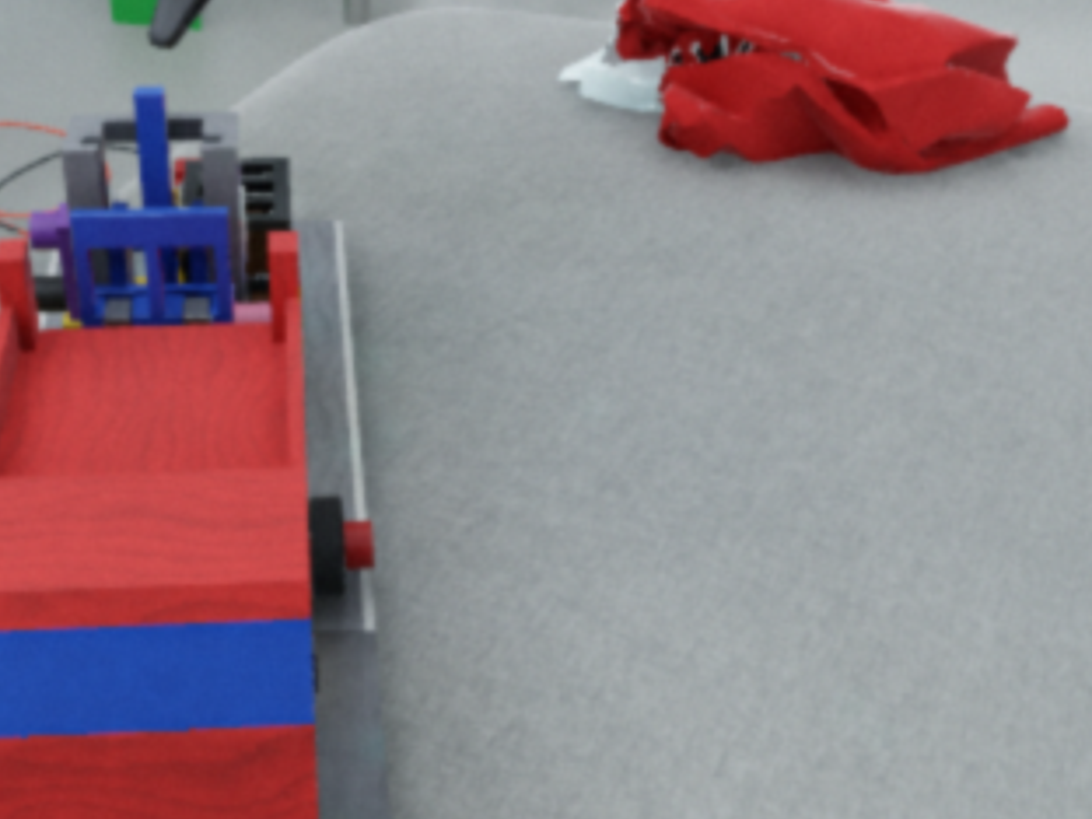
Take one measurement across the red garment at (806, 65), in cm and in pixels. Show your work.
True size ~ 19.9 cm
Edge pixels: (609, 41), (1028, 93)
Size in the image = sqrt((1028 - 609)**2 + (93 - 41)**2) = 422 px
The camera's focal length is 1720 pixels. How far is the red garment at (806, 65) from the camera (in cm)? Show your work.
Depth = focal length * true size / size in the image = 1720 * 19.9 / 422 = 81.1 cm
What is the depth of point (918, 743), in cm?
48.4
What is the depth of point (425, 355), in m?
0.64
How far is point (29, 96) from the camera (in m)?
1.78
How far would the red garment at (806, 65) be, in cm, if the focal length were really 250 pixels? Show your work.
Depth = focal length * true size / size in the image = 250 * 19.9 / 422 = 11.8 cm
